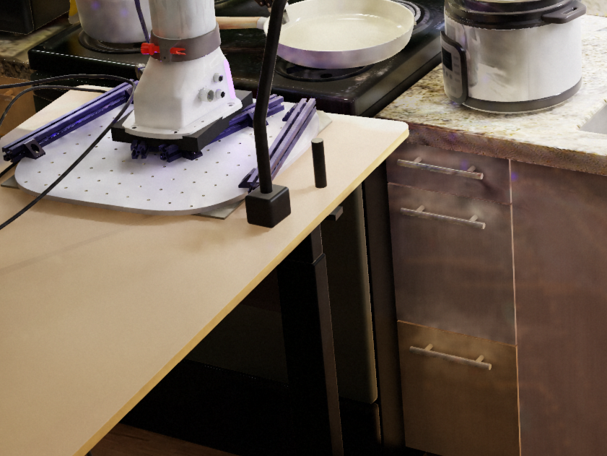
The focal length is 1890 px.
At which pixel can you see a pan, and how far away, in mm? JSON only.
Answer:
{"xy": [327, 42], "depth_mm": 3639}

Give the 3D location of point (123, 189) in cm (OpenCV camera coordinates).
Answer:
(-29.6, -6.3, 310.4)

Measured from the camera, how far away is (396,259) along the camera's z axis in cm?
368.9

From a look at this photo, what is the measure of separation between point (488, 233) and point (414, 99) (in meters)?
0.29

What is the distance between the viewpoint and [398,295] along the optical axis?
372.6 cm

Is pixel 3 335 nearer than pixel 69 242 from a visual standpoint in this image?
Yes

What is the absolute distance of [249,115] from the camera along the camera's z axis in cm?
328.0

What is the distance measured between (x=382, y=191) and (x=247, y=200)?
719mm

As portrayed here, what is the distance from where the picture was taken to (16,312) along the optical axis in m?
2.79

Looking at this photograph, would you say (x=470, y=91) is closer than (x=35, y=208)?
No

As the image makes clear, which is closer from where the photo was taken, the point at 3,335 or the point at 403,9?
the point at 3,335

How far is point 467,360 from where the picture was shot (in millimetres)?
3667

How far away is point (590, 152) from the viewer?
3314 millimetres

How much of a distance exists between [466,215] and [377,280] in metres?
0.24

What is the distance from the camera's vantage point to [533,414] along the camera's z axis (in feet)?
12.07

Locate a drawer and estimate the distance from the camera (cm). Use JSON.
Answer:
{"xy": [457, 410], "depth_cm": 377.5}

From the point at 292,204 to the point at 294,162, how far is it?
0.540ft

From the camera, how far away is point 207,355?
3934 mm

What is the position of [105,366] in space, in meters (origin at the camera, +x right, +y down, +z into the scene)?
(-0.275, 0.193, 2.623)
